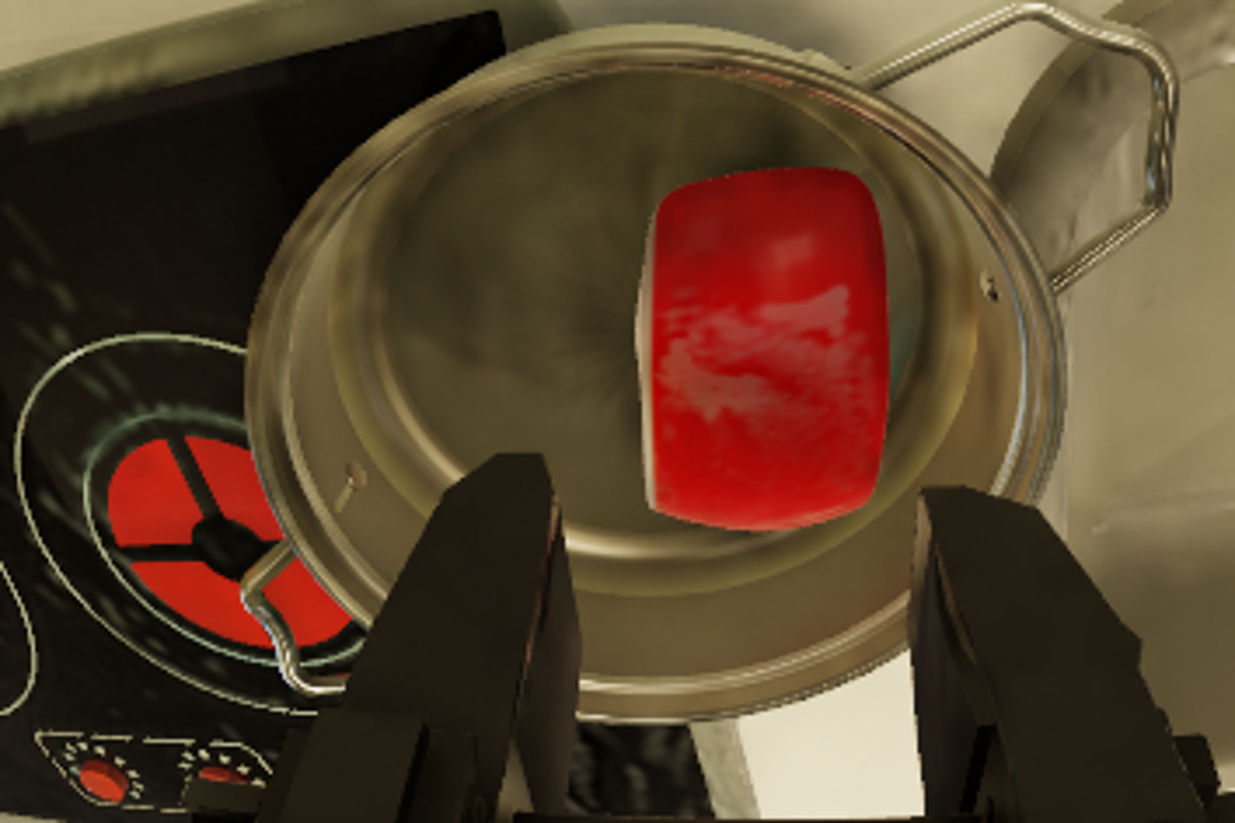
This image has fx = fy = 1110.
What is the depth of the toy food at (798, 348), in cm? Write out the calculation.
Physical span ≈ 2.8 cm
Endpoints: (638, 348), (888, 348)
Span in pixels = 888 - 638 = 250 px
Distance from the camera = focal length · physical span / span in pixels = 1110 · 2.8 / 250 = 12.4 cm
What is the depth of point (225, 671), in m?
0.199
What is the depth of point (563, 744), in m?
0.102
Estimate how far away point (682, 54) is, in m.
0.105
